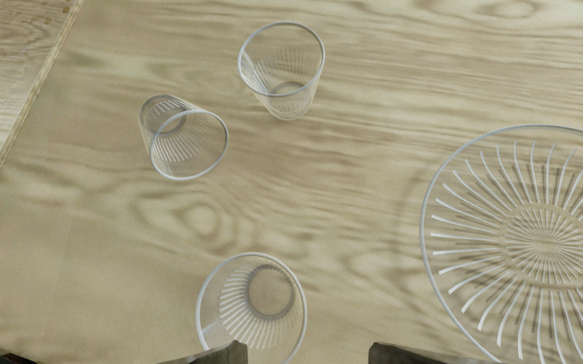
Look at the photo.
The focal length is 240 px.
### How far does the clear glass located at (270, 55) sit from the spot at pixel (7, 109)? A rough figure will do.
0.42 m.

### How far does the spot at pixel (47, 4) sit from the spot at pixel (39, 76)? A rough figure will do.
0.15 m.

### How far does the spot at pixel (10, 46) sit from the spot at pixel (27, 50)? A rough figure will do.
0.04 m.

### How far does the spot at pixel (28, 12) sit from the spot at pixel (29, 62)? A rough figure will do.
0.11 m.

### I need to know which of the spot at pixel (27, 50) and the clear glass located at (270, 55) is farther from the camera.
The spot at pixel (27, 50).

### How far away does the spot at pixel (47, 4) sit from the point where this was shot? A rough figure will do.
0.41 m.

